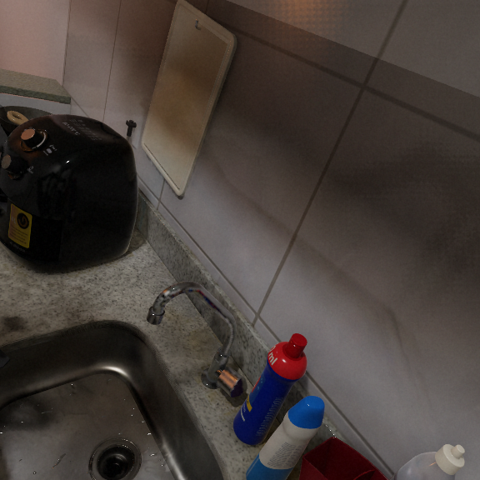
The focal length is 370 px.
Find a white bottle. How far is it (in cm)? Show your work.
Position in the image: (277, 464)
Edge pixels: (266, 441), (297, 462)
Span in the image = √((297 - 266)² + (462 - 441)²) = 37 px
Physical span ≈ 5.9 cm
Depth = focal length × physical span / span in the image = 370 × 5.9 / 37 = 59.0 cm
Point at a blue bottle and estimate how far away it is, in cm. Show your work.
Position in the image: (274, 377)
Edge pixels: (254, 385), (283, 403)
Span in the image = √((283 - 254)² + (403 - 385)²) = 34 px
Physical span ≈ 5.5 cm
Depth = focal length × physical span / span in the image = 370 × 5.5 / 34 = 59.9 cm
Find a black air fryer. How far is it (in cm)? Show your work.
Position in the image: (95, 174)
Edge pixels: (60, 272), (72, 115)
Span in the image = √((72 - 60)² + (272 - 115)²) = 157 px
Physical span ≈ 35.4 cm
Depth = focal length × physical span / span in the image = 370 × 35.4 / 157 = 83.4 cm
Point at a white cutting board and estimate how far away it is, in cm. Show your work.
Position in the image: (169, 123)
Edge pixels: (166, 180), (208, 16)
Span in the image = √((208 - 166)² + (180 - 16)²) = 169 px
Physical span ≈ 38.6 cm
Depth = focal length × physical span / span in the image = 370 × 38.6 / 169 = 84.5 cm
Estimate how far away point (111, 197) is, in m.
0.810
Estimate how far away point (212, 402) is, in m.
0.687
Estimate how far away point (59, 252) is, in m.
0.796
